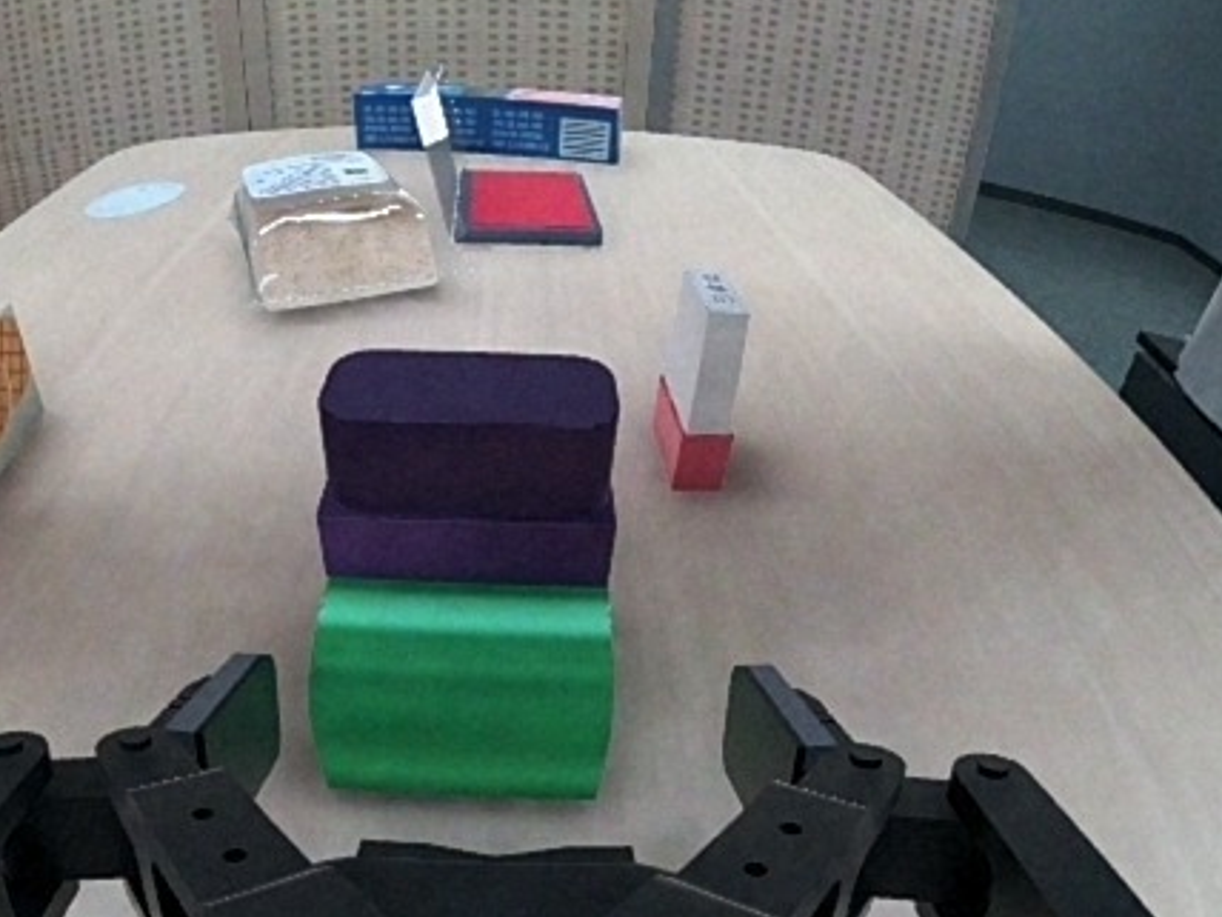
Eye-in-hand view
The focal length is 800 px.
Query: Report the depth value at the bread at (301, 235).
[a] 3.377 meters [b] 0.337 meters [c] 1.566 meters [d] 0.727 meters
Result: b
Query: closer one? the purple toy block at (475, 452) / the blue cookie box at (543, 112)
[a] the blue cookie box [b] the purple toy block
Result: b
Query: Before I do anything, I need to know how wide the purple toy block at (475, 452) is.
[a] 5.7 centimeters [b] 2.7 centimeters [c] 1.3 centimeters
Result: a
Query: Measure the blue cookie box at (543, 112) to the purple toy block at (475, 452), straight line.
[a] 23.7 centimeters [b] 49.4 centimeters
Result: b
